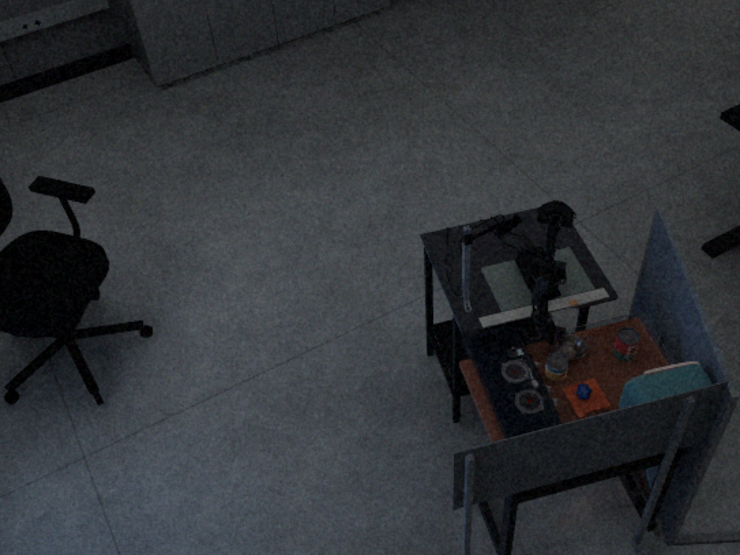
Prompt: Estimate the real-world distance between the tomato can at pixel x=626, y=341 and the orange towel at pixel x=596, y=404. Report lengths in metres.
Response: ~0.21 m.

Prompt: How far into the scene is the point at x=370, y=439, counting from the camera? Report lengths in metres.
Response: ~3.14 m.

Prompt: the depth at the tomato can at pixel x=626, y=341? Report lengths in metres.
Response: ~2.44 m.

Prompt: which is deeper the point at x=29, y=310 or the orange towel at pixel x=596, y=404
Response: The point at x=29, y=310.

